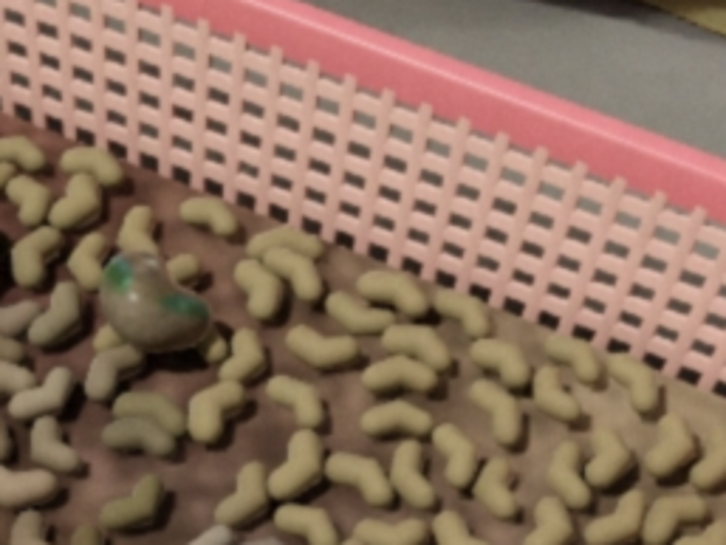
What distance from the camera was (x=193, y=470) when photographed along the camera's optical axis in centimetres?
52.2

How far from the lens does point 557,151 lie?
0.529 meters

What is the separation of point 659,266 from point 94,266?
0.156m

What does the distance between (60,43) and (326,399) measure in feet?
0.405

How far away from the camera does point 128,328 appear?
20.77 inches

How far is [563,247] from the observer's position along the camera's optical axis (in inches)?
21.42

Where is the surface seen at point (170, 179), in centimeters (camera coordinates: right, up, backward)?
(-5.2, 2.5, -58.9)

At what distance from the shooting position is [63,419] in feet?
1.741

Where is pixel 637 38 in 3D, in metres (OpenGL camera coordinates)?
(0.084, 0.072, -0.666)

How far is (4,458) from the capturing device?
0.517 m

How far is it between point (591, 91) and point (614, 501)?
0.549 ft

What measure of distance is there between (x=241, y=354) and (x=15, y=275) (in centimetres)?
6.3

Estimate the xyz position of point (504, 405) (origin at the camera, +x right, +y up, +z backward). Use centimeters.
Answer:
(3.5, -3.3, -53.0)

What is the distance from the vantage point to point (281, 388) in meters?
0.531

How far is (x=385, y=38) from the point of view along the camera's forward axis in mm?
540

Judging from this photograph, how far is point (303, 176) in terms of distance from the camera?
56.9cm
